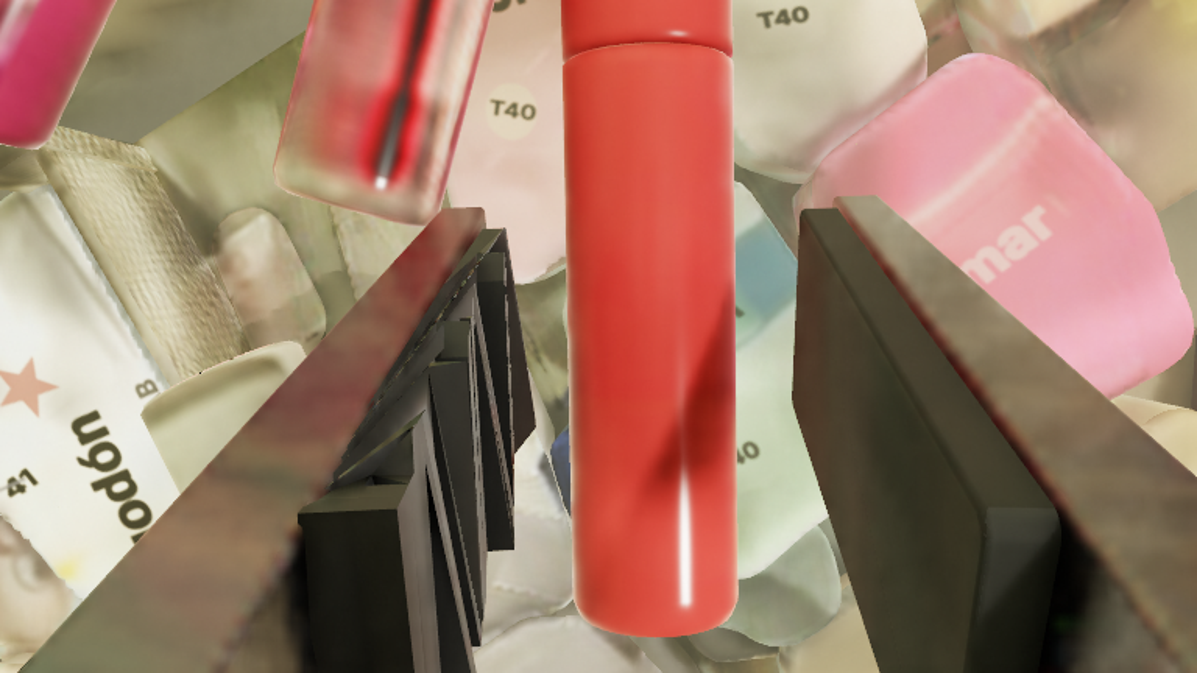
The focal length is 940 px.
The estimate for the length of the orange red lip gloss seen at (683,284) is 5.5 centimeters.
The breadth of the orange red lip gloss seen at (683,284) is about 1.6 centimeters.
